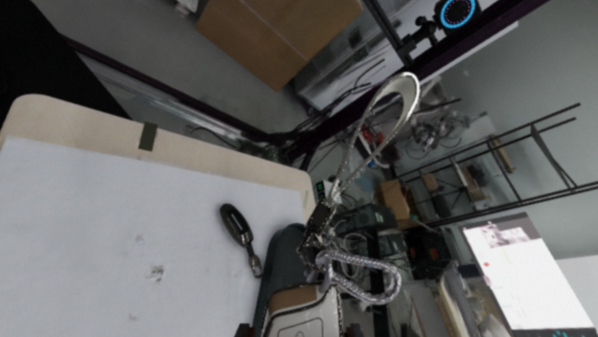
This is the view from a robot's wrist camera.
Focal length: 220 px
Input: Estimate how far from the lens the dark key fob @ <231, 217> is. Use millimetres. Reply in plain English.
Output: Looking through the camera, the dark key fob @ <231, 217> is about 423 mm away.
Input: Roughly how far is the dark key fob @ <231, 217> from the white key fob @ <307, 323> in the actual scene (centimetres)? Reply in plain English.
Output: As the crow flies, the dark key fob @ <231, 217> to the white key fob @ <307, 323> is 35.6 cm.
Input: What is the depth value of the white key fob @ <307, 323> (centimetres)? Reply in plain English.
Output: The white key fob @ <307, 323> lies at roughly 9.4 cm from the camera.
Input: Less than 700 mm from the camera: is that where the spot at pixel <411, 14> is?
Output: no
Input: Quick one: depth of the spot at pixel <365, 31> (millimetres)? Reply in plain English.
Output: The distance from the camera to the spot at pixel <365, 31> is 1516 mm.
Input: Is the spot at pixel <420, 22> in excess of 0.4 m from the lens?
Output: yes
